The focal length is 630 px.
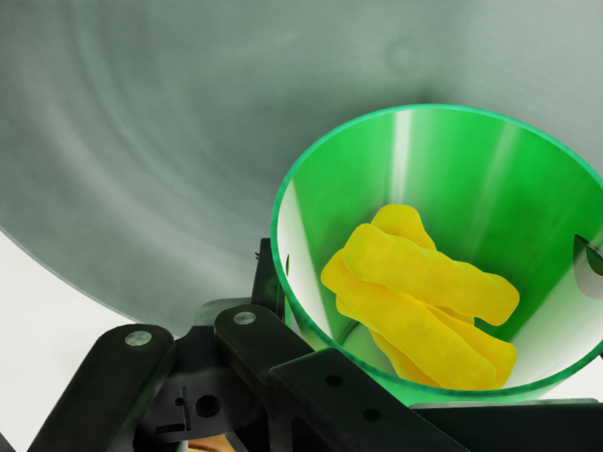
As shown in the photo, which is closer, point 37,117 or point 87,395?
point 87,395

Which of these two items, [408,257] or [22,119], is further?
[22,119]

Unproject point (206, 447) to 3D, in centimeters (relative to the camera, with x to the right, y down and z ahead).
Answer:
(-4.2, 9.9, 28.5)

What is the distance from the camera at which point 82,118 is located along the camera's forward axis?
0.637 ft

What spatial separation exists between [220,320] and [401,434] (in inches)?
1.84

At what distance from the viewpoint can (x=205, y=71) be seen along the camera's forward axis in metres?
0.185

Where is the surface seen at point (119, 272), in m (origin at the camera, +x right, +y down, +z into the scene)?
(-0.063, 0.016, 0.221)

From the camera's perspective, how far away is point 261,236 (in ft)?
0.778

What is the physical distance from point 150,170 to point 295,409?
13.9cm

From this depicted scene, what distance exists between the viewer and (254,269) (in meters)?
0.245

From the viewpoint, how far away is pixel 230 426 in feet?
0.389

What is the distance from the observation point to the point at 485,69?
0.182 meters

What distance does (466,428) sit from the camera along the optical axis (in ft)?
0.300

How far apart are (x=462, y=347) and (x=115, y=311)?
0.119 metres

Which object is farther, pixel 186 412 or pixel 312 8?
pixel 312 8

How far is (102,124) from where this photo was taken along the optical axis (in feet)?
0.649

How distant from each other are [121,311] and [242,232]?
51 mm
